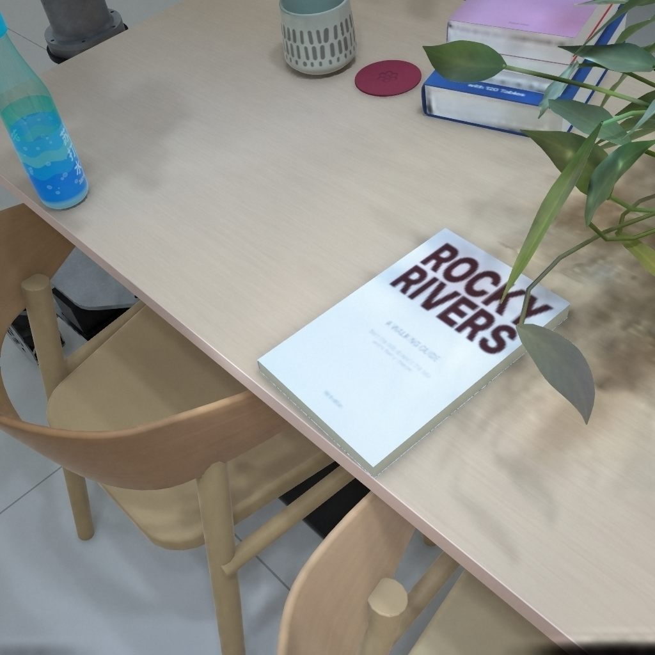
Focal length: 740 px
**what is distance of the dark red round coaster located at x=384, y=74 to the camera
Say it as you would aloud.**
Ninety-nine centimetres.

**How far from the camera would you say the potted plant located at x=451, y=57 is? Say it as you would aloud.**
Fifty-three centimetres.

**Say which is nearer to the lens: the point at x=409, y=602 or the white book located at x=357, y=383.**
The white book located at x=357, y=383.

